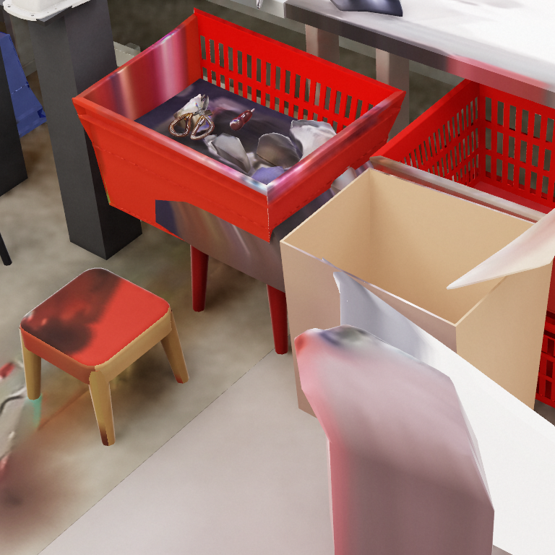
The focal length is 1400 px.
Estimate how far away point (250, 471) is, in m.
3.10
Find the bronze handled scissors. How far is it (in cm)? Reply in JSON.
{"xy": [201, 121], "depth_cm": 335.2}
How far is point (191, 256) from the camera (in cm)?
342.7
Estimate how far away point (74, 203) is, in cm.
368.2
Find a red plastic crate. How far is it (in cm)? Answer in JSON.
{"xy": [125, 157], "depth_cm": 327.0}
